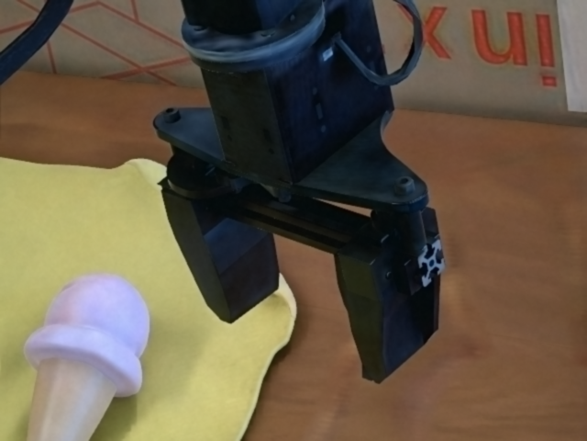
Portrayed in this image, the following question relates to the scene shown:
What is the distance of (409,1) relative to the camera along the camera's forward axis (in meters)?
0.49

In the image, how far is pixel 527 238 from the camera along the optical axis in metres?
0.65

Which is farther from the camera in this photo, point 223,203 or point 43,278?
point 43,278

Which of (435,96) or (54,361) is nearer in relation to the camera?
(54,361)

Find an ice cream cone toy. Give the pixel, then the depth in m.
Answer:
(74,388), 0.609 m

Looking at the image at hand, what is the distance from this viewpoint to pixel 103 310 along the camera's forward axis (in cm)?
61.5

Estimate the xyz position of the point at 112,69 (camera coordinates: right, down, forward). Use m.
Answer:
(-0.077, -0.064, 0.778)

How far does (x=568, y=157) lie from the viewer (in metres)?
0.67

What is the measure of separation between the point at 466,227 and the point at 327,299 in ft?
0.19

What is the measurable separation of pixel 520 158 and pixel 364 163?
0.18 m

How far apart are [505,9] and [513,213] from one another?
7.6 centimetres

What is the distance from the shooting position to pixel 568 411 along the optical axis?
0.59m

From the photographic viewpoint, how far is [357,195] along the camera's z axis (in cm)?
49.4

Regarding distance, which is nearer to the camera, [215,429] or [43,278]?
[215,429]

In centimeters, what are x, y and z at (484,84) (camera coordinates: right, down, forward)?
(7.3, -5.2, 69.5)

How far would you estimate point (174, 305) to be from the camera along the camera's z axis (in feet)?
2.18

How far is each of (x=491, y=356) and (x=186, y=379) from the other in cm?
10.7

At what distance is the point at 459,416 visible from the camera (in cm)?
59.6
